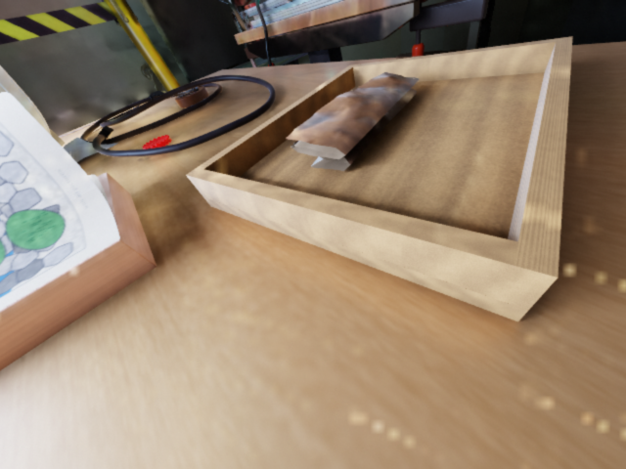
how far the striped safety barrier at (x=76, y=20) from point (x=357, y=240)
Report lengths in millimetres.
1330
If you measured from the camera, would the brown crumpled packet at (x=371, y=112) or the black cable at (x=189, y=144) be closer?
brown crumpled packet
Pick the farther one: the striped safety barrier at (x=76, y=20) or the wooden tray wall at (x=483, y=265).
striped safety barrier
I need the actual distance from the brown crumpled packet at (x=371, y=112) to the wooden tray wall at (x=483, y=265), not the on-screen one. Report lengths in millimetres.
115
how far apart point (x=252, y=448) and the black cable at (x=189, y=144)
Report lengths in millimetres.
273
